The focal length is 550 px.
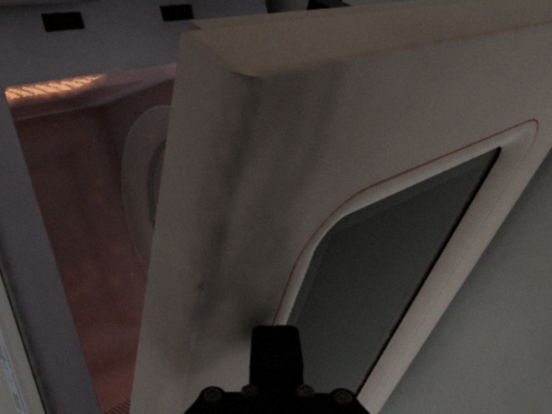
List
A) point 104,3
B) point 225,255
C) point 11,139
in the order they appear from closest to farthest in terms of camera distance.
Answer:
1. point 225,255
2. point 11,139
3. point 104,3

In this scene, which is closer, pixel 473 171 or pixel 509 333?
pixel 473 171

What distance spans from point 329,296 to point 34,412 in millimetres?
212

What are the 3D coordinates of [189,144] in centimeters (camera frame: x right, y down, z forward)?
(-2.0, -1.4, 12.5)

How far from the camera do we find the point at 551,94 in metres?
0.248

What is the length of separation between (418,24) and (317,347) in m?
0.164

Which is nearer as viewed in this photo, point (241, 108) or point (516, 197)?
point (241, 108)

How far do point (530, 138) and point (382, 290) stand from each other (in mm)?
103

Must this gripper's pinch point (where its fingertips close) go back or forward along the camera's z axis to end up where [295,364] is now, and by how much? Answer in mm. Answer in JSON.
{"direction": "back", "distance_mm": 25}

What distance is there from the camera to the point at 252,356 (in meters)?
0.168

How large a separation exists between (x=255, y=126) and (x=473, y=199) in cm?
20.2

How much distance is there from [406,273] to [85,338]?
1.445 feet

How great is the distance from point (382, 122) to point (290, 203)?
0.116 ft

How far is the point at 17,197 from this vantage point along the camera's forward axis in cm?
30.9

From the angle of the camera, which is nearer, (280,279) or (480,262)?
(280,279)

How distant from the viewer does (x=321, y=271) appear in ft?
0.696

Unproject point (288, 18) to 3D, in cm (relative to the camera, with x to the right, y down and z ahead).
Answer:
(0.3, -4.6, 13.6)

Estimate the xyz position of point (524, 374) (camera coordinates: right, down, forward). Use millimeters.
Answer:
(167, 113, 377)

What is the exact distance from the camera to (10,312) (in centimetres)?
30.5

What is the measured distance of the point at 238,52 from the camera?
114 mm

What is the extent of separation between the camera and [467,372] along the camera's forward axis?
412 millimetres

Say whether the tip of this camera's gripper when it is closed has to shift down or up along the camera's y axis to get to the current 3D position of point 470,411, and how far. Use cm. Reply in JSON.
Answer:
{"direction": "down", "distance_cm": 11.0}

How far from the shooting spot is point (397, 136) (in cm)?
16.8

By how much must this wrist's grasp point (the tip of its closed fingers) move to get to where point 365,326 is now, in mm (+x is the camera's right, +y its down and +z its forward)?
(50, 22, 112)

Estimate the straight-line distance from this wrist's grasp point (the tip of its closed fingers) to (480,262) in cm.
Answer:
23.2

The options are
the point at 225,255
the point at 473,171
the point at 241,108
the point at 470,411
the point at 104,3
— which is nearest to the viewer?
the point at 241,108

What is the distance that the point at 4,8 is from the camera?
0.306 meters
